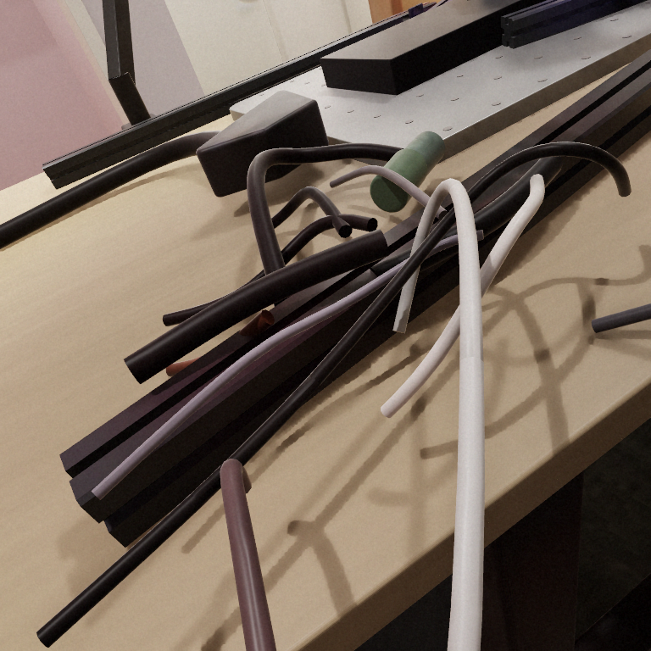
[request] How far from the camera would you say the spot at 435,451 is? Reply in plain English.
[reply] Roughly 5.6 inches.
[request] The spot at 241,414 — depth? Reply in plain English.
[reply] The camera is 6.1 inches from the spot at 241,414.
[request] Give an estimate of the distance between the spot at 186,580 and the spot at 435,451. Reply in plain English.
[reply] Roughly 3.1 inches.
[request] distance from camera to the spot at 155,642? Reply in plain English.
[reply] The depth is 4.8 inches.
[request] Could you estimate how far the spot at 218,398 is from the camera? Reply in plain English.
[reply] Close to 5.8 inches.
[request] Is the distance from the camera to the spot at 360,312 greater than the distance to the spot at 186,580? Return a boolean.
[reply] True
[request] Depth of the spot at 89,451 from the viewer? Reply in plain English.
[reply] I'd say 5.8 inches.
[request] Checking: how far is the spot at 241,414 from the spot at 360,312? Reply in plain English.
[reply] I'd say 2.1 inches.
